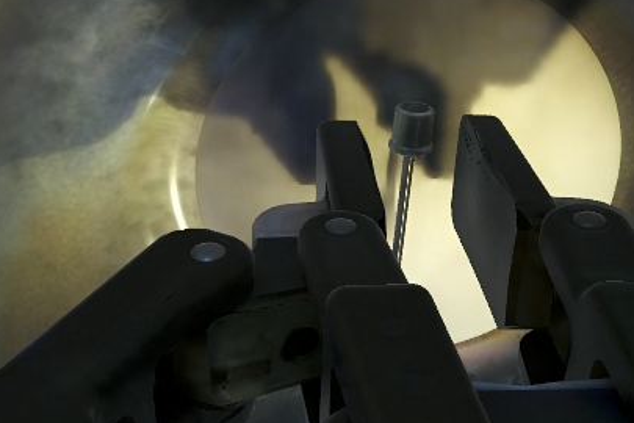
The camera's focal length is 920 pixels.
- the spot at pixel [620, 138] horizontal side vs hand: right
- the spot at pixel [213, 33] lateral side relative to the gripper: left
- up/down move to align with the spot at pixel [323, 18] (tool frame) (cm; positive means down): -3
